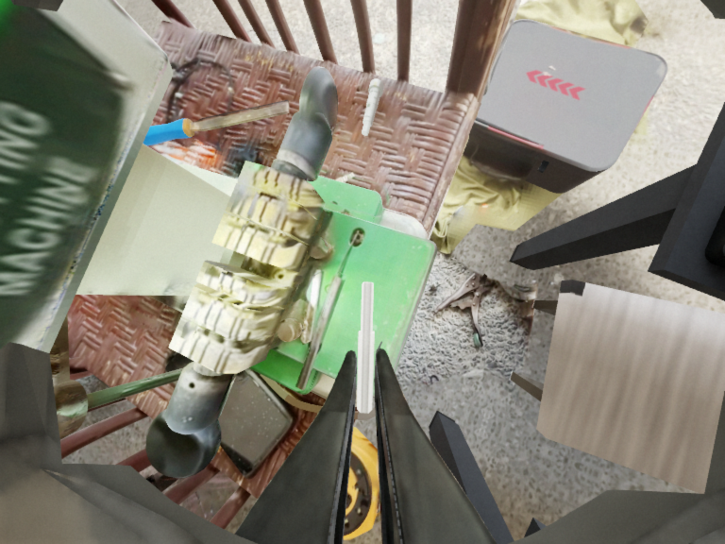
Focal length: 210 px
What's the camera-distance offset of the thin metal rod at pixel [329, 311] beyond the white stepped rod at pixel [363, 334]? Use a full sentence. How much farther the thin metal rod at pixel [329, 311] is than the white stepped rod at pixel [363, 334] from the camera: 4.0 cm.
What's the camera-distance offset of the blue handled file at pixel [156, 131] beyond the white stepped cylinder at pixel [374, 92]? Use a full sentence. How much farther the blue handled file at pixel [156, 131] is than the white stepped cylinder at pixel [374, 92] from the camera: 4.6 cm.
What's the camera-distance offset of point [149, 272] beyond point [159, 502]? Use a full sentence. How much farther point [149, 272] is than point [159, 502] from the camera: 15.1 cm.
